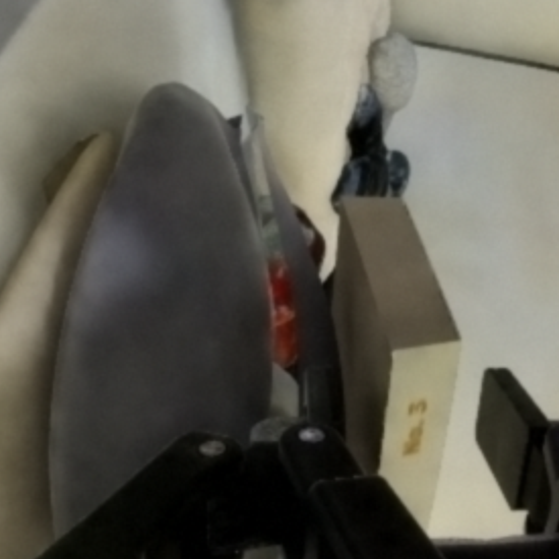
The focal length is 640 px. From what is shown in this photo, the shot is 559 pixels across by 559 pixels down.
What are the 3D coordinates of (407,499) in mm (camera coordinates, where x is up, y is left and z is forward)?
(-49, -29, 135)

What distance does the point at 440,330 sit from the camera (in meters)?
0.131

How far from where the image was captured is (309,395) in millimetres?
142

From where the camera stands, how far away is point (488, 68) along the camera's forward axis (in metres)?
0.785

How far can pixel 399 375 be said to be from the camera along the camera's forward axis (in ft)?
0.400

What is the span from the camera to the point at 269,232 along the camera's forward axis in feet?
1.292

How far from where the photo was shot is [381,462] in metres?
0.129

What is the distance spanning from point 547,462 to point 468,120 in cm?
69.1

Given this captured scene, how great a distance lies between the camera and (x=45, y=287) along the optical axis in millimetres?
169

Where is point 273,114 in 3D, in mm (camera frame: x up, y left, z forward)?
(111, 4, 420)

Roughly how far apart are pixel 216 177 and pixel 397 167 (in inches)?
17.57

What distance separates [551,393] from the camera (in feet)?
1.872

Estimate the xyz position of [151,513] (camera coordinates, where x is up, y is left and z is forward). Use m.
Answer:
(-0.036, 0.019, 0.091)

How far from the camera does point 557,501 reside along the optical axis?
0.321 feet
